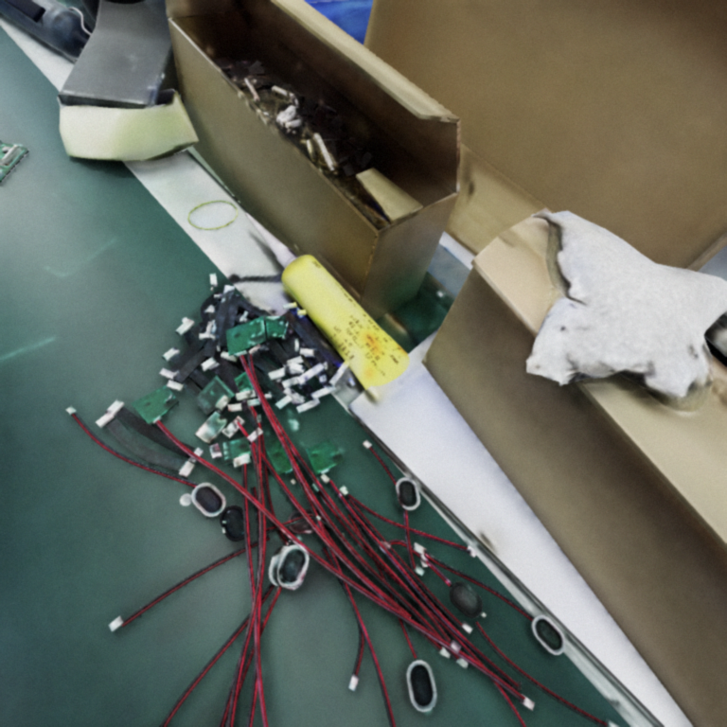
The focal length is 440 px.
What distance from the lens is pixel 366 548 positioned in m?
0.221

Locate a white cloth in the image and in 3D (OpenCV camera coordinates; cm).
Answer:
(587, 321), at (8.3, -1.6, 16.4)

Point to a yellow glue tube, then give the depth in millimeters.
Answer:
(374, 345), 275 millimeters

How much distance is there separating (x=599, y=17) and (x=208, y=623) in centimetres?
35.4

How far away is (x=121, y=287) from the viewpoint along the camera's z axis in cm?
27.7

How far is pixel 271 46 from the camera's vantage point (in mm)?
356

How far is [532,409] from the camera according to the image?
213 mm

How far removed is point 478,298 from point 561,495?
0.105m

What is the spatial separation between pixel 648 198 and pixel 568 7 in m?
0.113

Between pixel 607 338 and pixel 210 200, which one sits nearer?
pixel 607 338

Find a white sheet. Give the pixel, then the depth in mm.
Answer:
[510, 525], 236 mm

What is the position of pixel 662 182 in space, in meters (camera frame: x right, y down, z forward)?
(0.168, -0.102, 0.249)

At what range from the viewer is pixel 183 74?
1.155 ft

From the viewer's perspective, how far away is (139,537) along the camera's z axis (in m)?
0.206

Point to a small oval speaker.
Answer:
(290,565)

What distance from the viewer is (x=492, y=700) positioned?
19.7cm

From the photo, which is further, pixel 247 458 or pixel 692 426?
pixel 247 458

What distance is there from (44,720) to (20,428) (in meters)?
0.128

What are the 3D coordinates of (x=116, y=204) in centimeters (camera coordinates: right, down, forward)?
(-17.5, -11.2, 31.3)

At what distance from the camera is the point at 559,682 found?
205 millimetres

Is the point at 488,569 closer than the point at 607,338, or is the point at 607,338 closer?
the point at 607,338
